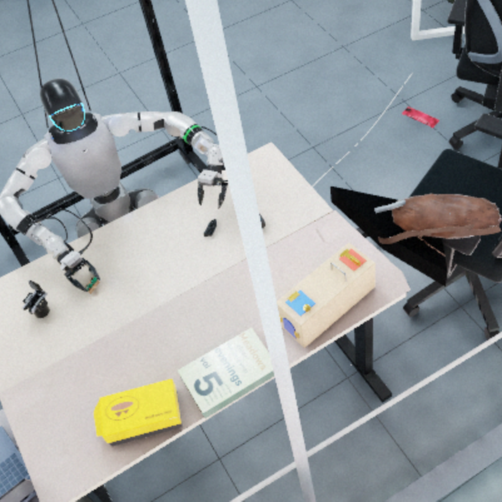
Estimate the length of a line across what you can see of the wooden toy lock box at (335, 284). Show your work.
Real span ~ 33.1 cm
Edge pixels: (284, 330), (368, 257)
Span in the image = sqrt((368 - 284)**2 + (330 - 257)**2) = 111 px
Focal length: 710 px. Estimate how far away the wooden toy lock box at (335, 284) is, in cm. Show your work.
Distance from the camera = focal length * real span / span in the image = 710 * 33.1 / 111 = 211.7 cm
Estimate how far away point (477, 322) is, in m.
3.041
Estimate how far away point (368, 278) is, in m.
2.152
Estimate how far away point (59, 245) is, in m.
2.238
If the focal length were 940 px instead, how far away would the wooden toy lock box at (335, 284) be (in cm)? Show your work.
Distance from the camera = focal length * real span / span in the image = 940 * 33.1 / 111 = 280.3 cm
